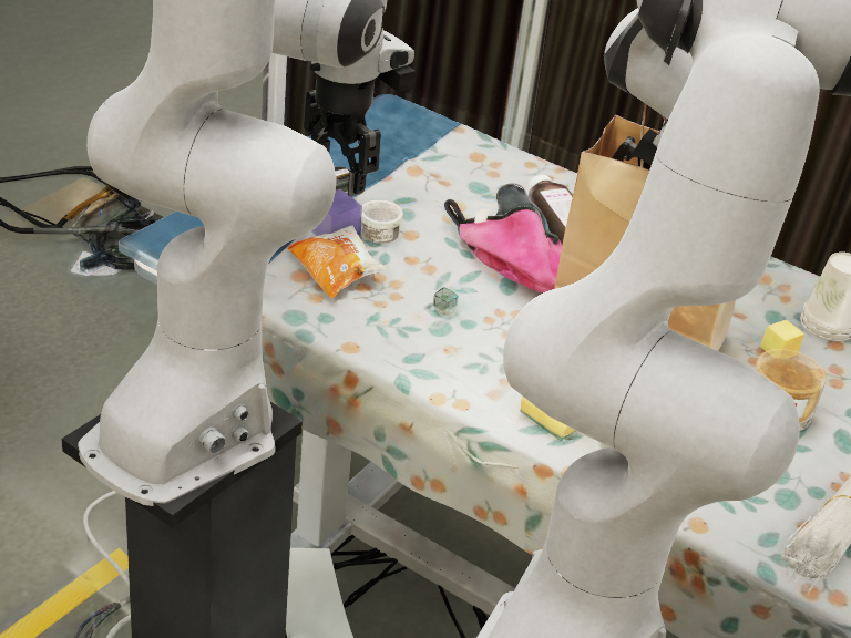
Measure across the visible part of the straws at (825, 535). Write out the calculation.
Actual size ≈ 5.0 cm
Opposite edges: (810, 521), (844, 552)
Apparent size = sqrt((844 - 810)^2 + (552 - 521)^2) = 46 px
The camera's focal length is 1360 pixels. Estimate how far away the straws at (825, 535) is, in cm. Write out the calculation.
Depth = focal length * actual size / apparent size = 1360 * 5.0 / 46 = 147.8 cm
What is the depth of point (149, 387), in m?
1.44
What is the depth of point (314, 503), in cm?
229.3
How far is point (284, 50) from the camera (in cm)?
160.3
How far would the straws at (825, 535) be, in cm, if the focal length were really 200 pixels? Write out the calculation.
Depth = focal length * actual size / apparent size = 200 * 5.0 / 46 = 21.7 cm
